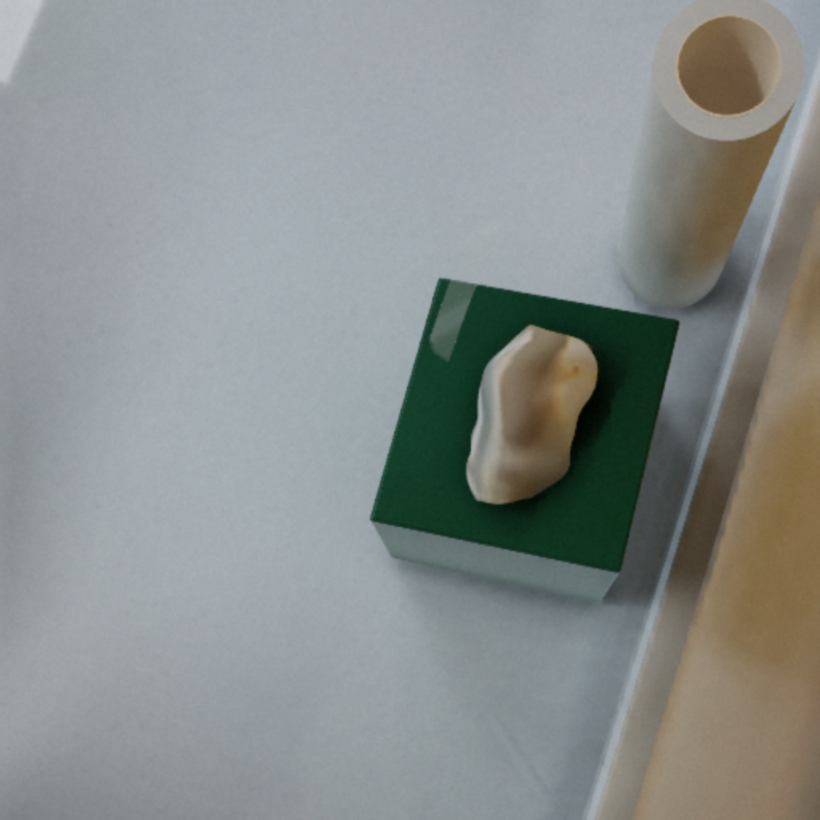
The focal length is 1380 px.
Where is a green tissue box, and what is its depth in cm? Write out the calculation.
Position in the image: (591, 545)
Edge pixels: (411, 374), (651, 442)
Apparent span = sqrt((651 - 411)**2 + (442 - 374)**2) = 249 px
Actual span ~ 10.7 cm
Distance = focal length * actual span / apparent span = 1380 * 10.7 / 249 = 59.3 cm
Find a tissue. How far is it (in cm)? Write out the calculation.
Position in the image: (537, 455)
Edge pixels: (504, 502), (553, 331)
Apparent span = sqrt((553 - 504)**2 + (502 - 331)**2) = 178 px
Actual span ~ 7.3 cm
Distance = focal length * actual span / apparent span = 1380 * 7.3 / 178 = 56.6 cm
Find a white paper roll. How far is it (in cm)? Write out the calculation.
Position in the image: (748, 98)
Edge pixels: (637, 139), (766, 165)
Apparent span = sqrt((766 - 637)**2 + (165 - 139)**2) = 132 px
Actual span ~ 5.4 cm
Distance = focal length * actual span / apparent span = 1380 * 5.4 / 132 = 56.5 cm
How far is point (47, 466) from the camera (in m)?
0.718
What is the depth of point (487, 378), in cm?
57.0
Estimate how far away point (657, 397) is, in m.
0.585
